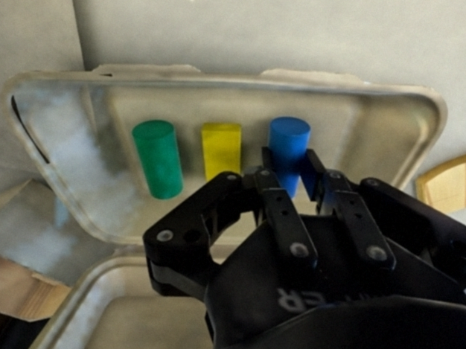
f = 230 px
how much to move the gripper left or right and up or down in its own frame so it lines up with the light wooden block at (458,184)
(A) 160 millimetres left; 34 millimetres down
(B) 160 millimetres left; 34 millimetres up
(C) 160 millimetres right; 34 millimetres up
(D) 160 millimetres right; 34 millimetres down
D
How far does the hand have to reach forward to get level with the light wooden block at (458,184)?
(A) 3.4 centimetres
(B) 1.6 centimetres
B
